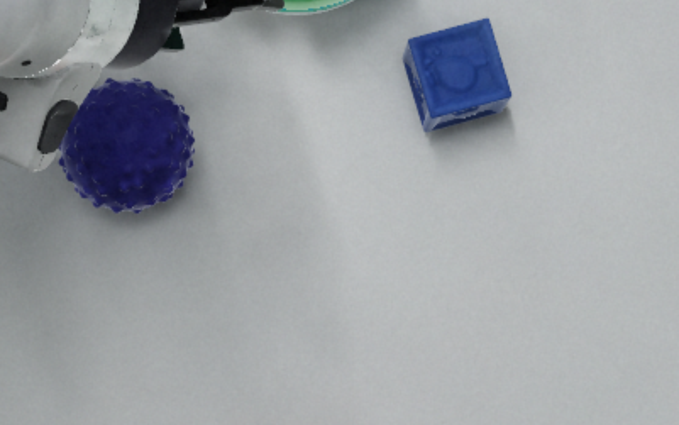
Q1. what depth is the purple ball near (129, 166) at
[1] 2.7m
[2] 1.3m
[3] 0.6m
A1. [2] 1.3m

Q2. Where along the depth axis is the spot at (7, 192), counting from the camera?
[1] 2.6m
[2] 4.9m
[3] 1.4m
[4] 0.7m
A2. [3] 1.4m

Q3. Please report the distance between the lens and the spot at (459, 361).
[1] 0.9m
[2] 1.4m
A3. [2] 1.4m

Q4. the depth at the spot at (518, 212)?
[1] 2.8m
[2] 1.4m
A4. [2] 1.4m

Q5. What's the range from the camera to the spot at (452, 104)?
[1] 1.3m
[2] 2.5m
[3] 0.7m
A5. [1] 1.3m

